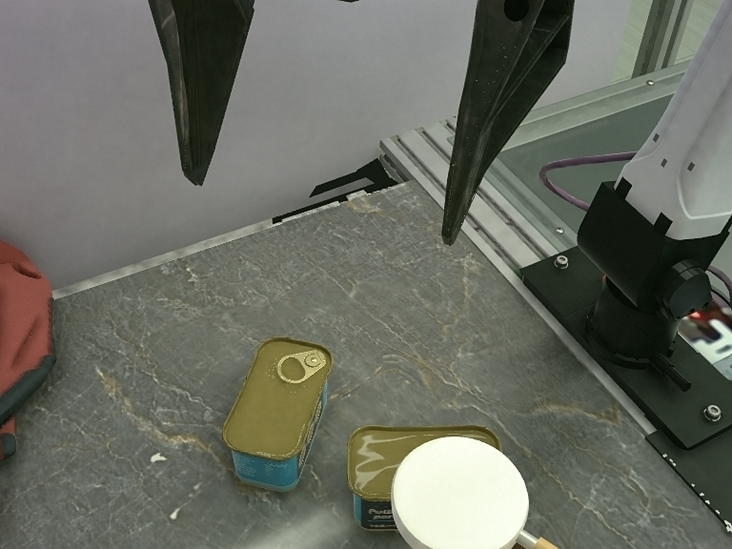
Distance of the rectangular canned food at (x=283, y=430) from the lens? 556 millimetres.
Distance of point (x=408, y=121) from the lens? 858 millimetres.
Distance of point (x=608, y=324) from the lens? 634 millimetres.
Distance of point (x=331, y=516) from the lens? 565 millimetres.
Distance of point (x=292, y=290) from the lens? 711 millimetres.
Distance of point (x=387, y=540) from the lens? 553 millimetres.
